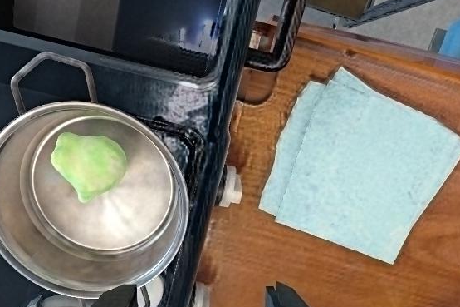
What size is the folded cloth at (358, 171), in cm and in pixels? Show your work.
Real size ≈ 12.1 cm
Opposite edges: (283, 130), (425, 208)
Size in the image = √((425 − 283)² + (208 − 130)²) = 162 px
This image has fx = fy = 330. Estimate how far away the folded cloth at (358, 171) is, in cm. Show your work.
Distance = focal length × real size / size in the image = 330 × 12.1 / 162 = 24.6 cm
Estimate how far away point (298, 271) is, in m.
0.256
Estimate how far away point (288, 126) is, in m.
0.225
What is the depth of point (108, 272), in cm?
18.0
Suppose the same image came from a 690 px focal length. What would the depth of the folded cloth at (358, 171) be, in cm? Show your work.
Distance = focal length × real size / size in the image = 690 × 12.1 / 162 = 51.5 cm
